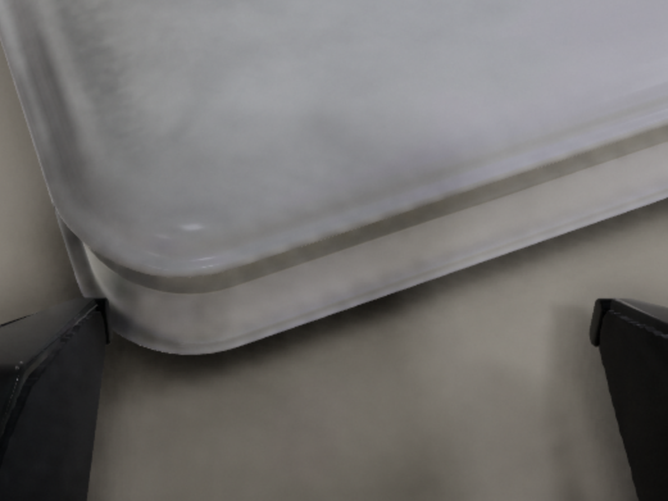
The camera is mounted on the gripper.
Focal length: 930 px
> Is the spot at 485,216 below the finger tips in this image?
no
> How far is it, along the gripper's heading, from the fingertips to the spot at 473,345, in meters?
0.007 m
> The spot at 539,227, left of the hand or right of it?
right
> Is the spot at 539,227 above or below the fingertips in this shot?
above
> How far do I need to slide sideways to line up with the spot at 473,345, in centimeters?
right 1.6 cm
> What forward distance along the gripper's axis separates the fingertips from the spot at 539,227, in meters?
0.011 m
